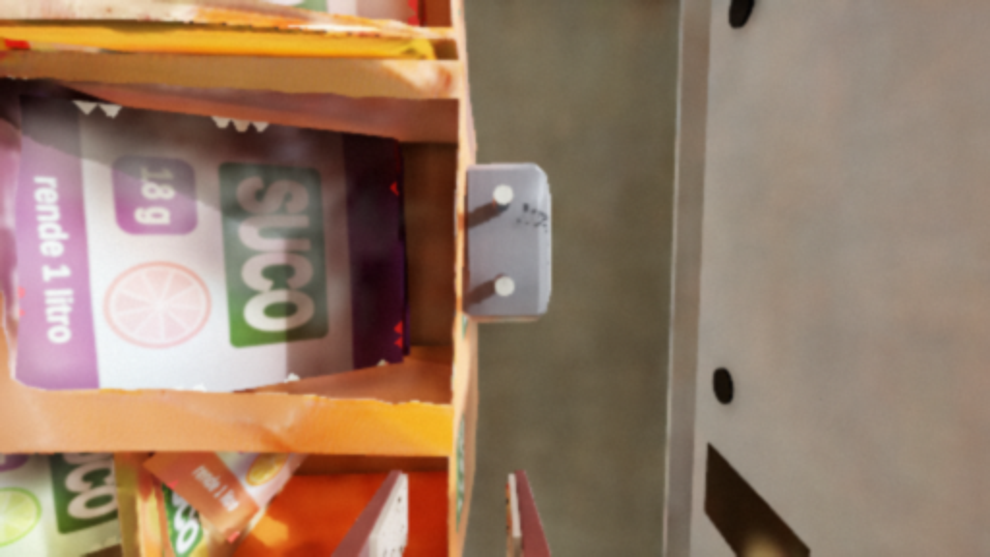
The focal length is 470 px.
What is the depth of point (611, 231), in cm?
41.1
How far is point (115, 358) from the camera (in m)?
0.12
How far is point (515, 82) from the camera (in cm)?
39.5
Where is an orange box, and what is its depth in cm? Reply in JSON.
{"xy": [217, 310], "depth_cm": 12.9}
